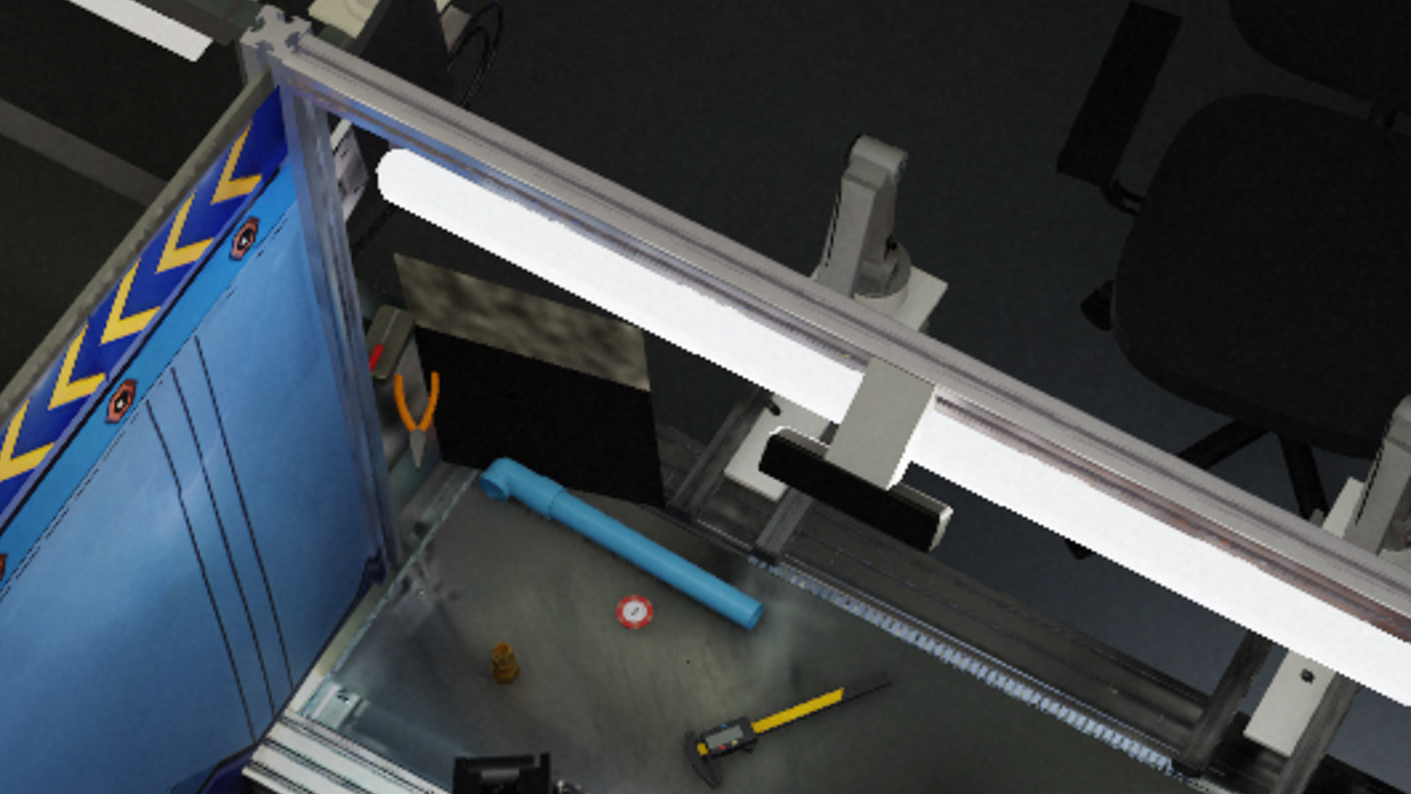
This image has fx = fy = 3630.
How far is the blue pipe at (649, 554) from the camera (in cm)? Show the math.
Actual size ≈ 34.6 cm
Edges: (487, 471), (761, 611)
Apparent size = √((761 − 487)² + (611 − 471)²) = 308 px
Depth = focal length × actual size ÷ apparent size = 3630 × 34.6 ÷ 308 = 407.8 cm
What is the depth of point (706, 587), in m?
3.952
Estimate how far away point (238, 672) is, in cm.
370.6
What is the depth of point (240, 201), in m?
3.216
